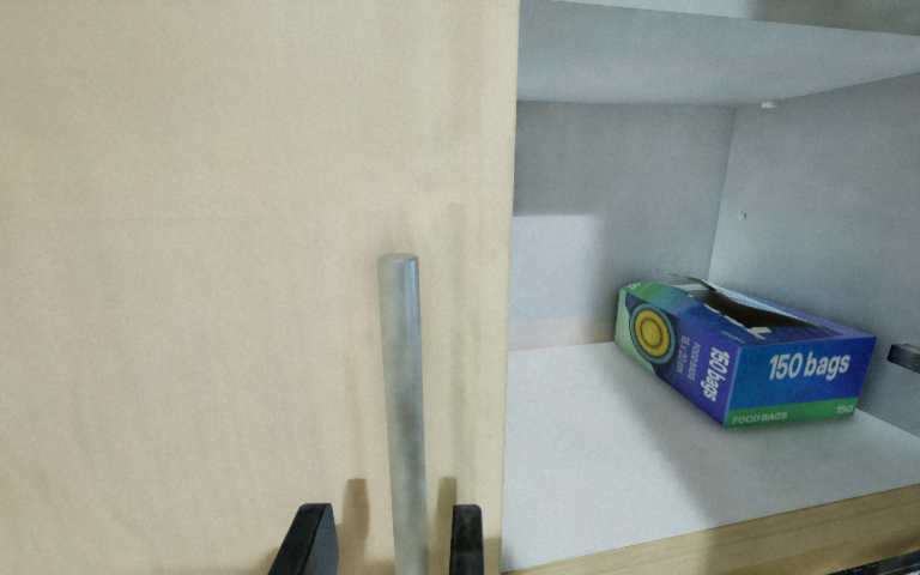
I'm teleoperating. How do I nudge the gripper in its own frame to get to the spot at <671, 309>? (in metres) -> right by 0.238 m; down by 0.053 m; forward by 0.305 m
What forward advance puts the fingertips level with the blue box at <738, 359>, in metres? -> about 0.215 m
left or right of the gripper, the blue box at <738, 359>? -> right
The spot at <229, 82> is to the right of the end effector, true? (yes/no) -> no
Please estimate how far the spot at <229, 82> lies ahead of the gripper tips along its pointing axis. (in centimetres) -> about 5.1 cm
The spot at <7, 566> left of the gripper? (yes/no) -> yes
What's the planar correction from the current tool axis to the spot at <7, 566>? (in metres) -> left by 0.144 m; down by 0.048 m
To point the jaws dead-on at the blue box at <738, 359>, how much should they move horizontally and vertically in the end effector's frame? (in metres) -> right by 0.249 m; down by 0.064 m
